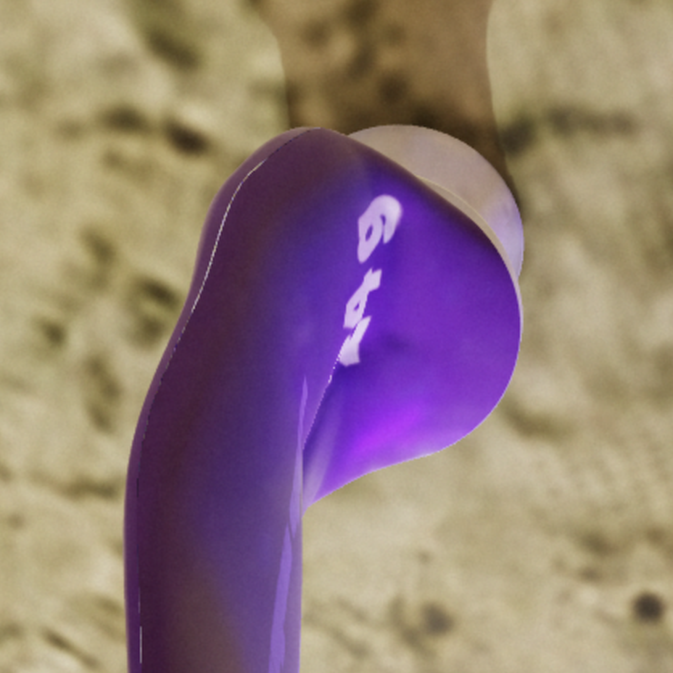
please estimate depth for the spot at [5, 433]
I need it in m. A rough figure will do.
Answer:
0.17
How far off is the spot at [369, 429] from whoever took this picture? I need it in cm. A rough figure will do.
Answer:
12
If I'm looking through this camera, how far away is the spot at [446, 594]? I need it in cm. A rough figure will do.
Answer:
17
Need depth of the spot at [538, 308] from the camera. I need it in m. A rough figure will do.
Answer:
0.15
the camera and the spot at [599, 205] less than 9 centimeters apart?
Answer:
no
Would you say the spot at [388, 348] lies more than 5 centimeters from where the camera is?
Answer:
yes
